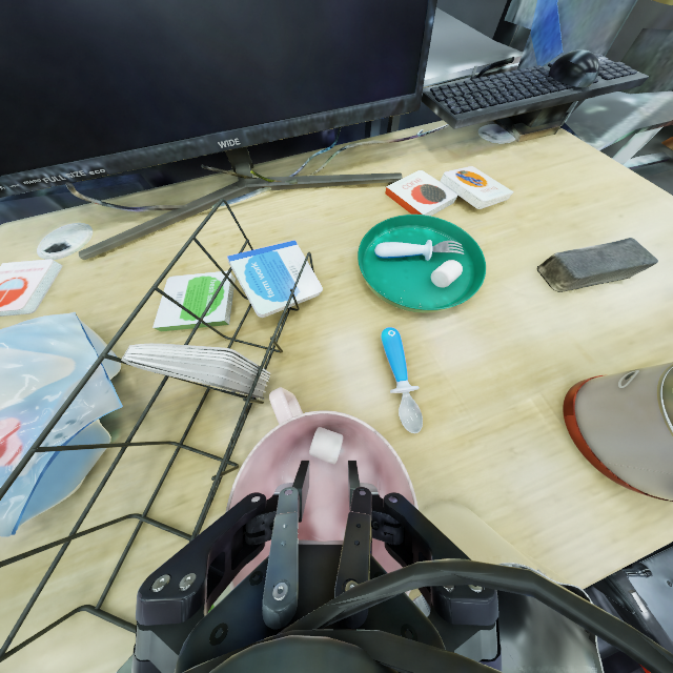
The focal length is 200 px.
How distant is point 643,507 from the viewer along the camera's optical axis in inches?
7.58

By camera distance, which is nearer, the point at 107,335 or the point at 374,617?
the point at 374,617

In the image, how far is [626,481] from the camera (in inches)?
7.37

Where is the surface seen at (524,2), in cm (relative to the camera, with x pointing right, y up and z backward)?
(53.2, 94.7, -56.6)

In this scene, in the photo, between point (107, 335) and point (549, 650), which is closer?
point (549, 650)

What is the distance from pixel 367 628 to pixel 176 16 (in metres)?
0.56

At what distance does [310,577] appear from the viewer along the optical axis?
0.264ft

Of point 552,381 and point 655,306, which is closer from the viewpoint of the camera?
point 552,381

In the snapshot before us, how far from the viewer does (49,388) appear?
196 millimetres

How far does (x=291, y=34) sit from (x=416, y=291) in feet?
1.32

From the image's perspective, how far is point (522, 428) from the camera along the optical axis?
0.22 m

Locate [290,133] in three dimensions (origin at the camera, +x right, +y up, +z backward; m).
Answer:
(-0.081, 0.360, -0.354)

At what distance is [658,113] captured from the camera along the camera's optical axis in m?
0.57

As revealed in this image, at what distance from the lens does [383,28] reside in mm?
300

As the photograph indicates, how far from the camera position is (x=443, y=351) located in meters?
0.26

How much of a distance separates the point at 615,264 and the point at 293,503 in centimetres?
47.1

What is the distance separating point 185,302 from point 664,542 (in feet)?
1.91
